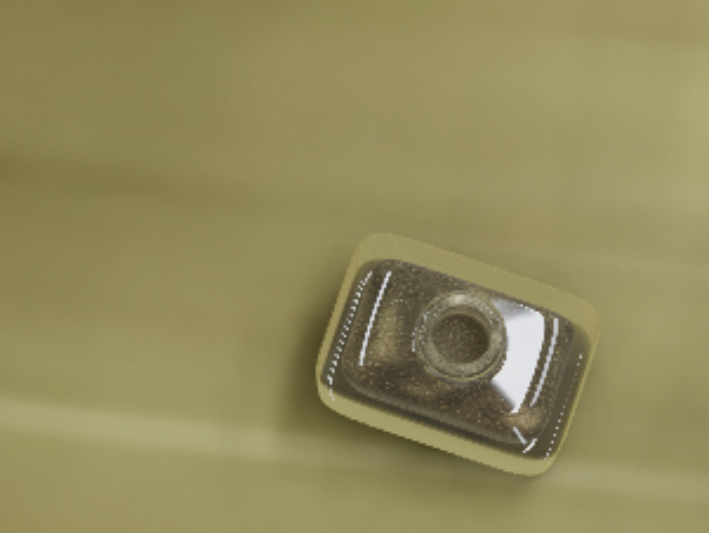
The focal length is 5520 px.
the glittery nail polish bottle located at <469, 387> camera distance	73.1 centimeters
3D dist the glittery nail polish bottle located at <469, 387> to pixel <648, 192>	5.4 centimeters
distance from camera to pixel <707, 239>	76.9 centimeters
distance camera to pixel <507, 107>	77.1 centimeters
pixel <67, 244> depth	76.9 centimeters
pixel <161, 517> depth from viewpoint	76.5 centimeters
